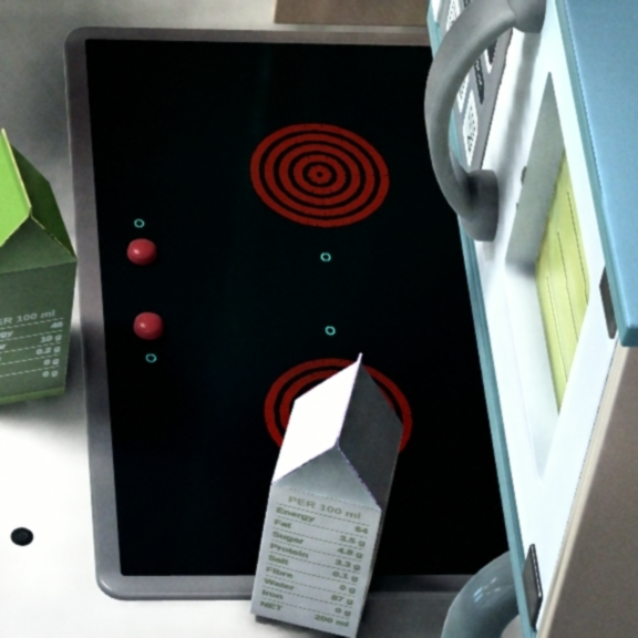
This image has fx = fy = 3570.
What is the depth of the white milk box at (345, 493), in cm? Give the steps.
Real size ≈ 3.8 cm
Opposite edges: (272, 478), (387, 502)
Apparent size = √((387 - 272)² + (502 - 478)²) = 117 px
Distance = focal length × real size / apparent size = 3570 × 3.8 / 117 = 115.9 cm
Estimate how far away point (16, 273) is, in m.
1.209
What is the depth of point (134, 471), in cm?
124.6
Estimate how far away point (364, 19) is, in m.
1.410
